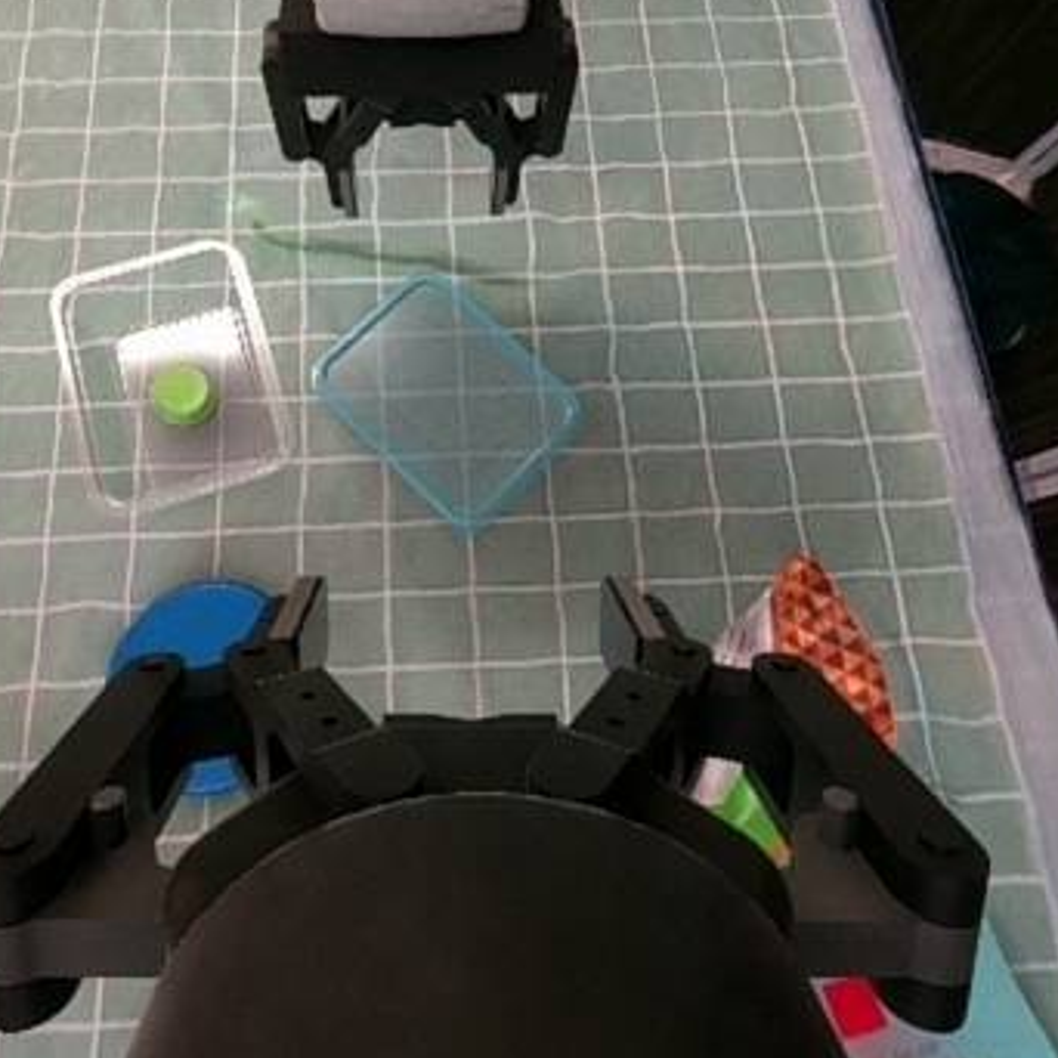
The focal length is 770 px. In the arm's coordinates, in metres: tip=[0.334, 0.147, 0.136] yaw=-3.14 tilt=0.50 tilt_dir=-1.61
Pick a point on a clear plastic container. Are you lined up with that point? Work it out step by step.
Clear plastic container: at (131, 310)
Going straight down, the gripper lands at: (448, 634)
Gap right in the picture ≈ -0.190 m
Gap up in the picture ≈ 0.186 m
Picture right, in the arm's axes = (cos(yaw), sin(yaw)) = (cos(-3.14), sin(-3.14)) = (-1.000, -0.002)
Picture up, in the arm's axes = (-sin(yaw), cos(yaw)) = (0.002, -1.000)
Move = gap right · picture right + gap up · picture up = -0.190 · (-1.000, -0.002) + 0.186 · (0.002, -1.000) = (0.190, -0.186) m
New position = tip + move = (0.334, 0.147) + (0.190, -0.186) = (0.524, -0.039) m
Length of the move = √(0.190² + (-0.186)²) = 0.266 m
Lined up (within 0.02 m)? 0.266 ≥ 0.02, so no
